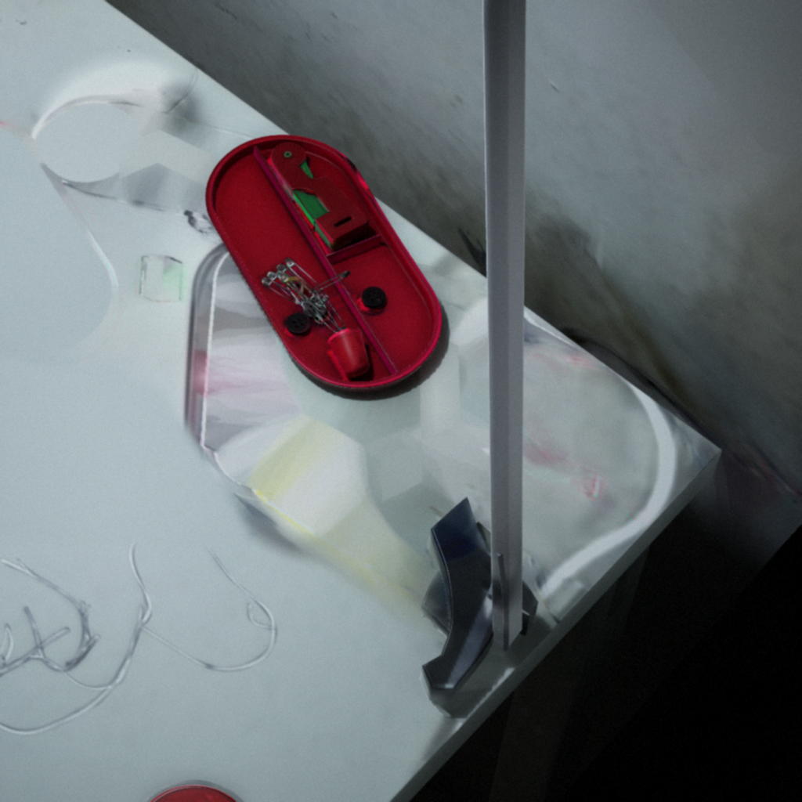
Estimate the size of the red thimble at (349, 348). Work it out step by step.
Physical size ≈ 2.1 cm
Endpoints: (341, 330), (362, 373)
Size in the image = √((362 - 341)² + (373 - 330)²) = 48 px
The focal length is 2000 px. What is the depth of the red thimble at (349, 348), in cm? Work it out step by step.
Distance from the camera = focal length · physical size / size in the image = 2000 · 2.1 / 48 = 87.5 cm
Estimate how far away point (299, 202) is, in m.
0.92
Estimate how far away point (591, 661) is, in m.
1.01
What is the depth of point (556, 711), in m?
1.06
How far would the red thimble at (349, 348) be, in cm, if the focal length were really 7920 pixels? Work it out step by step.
Distance from the camera = focal length · physical size / size in the image = 7920 · 2.1 / 48 = 346.5 cm
